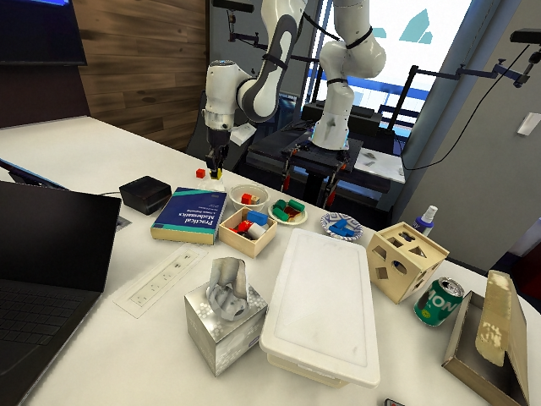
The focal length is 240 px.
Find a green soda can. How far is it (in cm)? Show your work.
Location: (438, 304)
Edge pixels: (421, 320), (456, 282)
Size in pixels = sqrt((456 - 421)^2 + (320 - 282)^2) = 52 px
Physical size ≈ 12.7 cm
Depth = focal length * physical size / size in pixels = 240 * 12.7 / 52 = 58.6 cm
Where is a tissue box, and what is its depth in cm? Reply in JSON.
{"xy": [232, 329], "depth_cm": 39.6}
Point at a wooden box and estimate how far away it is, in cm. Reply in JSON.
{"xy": [254, 247], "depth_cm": 67.8}
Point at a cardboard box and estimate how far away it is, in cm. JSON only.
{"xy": [489, 334], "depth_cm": 46.3}
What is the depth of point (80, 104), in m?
1.442
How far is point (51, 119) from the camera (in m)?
1.342
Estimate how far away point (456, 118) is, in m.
1.466
